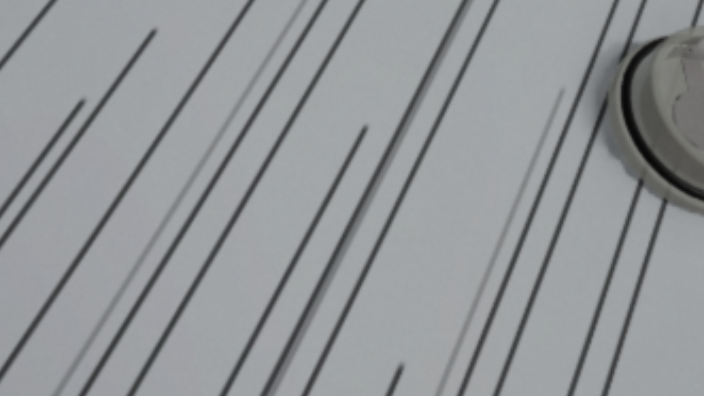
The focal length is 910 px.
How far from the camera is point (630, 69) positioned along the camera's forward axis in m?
0.134

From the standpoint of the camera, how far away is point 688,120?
0.134 m

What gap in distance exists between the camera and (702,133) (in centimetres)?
13.4

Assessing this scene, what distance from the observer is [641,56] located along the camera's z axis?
135 millimetres

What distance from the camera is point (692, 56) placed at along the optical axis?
13.9 cm

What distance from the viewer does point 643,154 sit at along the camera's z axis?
0.129 m

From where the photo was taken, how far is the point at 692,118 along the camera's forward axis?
135mm

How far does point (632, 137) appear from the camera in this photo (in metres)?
0.130

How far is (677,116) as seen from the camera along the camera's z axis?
0.440 ft
